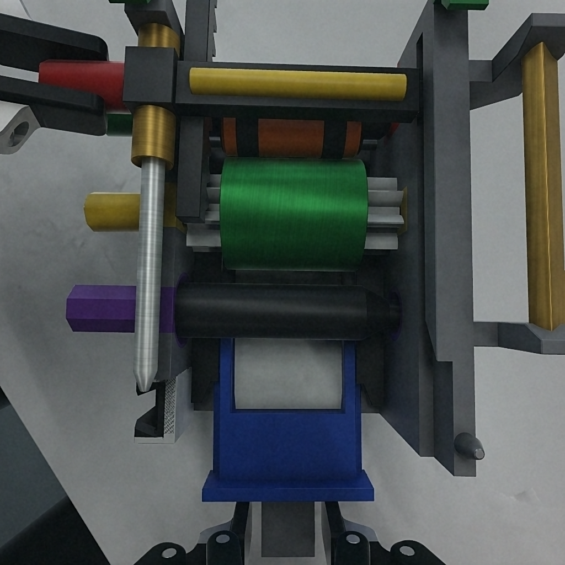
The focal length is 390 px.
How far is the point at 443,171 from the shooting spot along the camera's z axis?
127 mm

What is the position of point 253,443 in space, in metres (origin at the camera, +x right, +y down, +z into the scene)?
(-0.014, 0.075, 0.182)

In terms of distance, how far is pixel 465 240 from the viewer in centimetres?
12.6

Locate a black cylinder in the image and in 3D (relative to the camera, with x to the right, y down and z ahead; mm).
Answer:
(260, 311), at (-9, 12, 159)

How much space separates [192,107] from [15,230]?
193 mm

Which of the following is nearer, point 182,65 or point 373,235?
point 182,65

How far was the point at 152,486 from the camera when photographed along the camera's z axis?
249 mm

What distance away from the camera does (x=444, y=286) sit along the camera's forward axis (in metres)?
0.125

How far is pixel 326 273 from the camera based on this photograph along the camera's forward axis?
19.2 centimetres

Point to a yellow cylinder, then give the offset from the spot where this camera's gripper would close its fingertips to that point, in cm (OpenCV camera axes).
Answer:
(98, 209), offset (-7.8, -13.9, -2.8)

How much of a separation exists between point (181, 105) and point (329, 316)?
9.7 cm

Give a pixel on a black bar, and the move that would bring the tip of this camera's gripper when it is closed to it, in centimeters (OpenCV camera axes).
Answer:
[261,89], offset (-0.9, -17.5, -5.6)

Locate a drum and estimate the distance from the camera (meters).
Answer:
(268, 209), 0.146 meters

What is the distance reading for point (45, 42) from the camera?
130mm

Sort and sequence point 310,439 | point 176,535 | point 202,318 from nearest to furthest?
point 202,318, point 310,439, point 176,535

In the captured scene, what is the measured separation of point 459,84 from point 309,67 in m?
0.051

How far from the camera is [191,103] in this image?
13.6 centimetres

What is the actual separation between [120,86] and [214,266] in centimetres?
8.5

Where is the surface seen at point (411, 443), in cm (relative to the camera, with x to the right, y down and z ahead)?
(4.8, 6.0, 14.6)

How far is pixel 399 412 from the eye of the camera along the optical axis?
0.160 meters

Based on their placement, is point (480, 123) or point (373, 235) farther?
point (480, 123)
